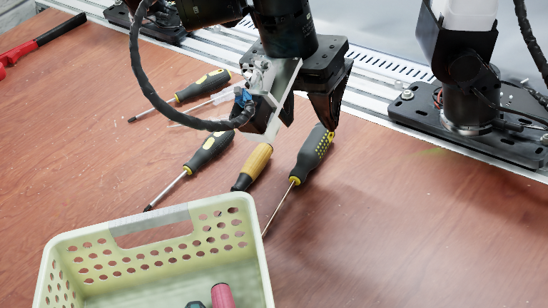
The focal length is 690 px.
Query: I need to know if pixel <242, 277> is closer than 54 in to the camera.
Result: yep
Query: What's the range from the camera to pixel <328, 40> (inches)?
Result: 28.7 in
Query: Tell me the distance from the viewpoint to the dark grey screwdriver at <317, 136>. In inches, please.
Result: 32.3 in
Query: Estimate the distance from the camera to the light green bin at <173, 284>. In inches, please.
Result: 28.3 in
Query: What is the Euclidean distance between the light green bin at <173, 284> and the dark grey screwdriver at <317, 136> (inches)?
Result: 9.6 in
Query: Is the yellow screwdriver at <246, 175> nearer the camera than pixel <476, 252>, or is it the reverse?
Result: pixel <476, 252>
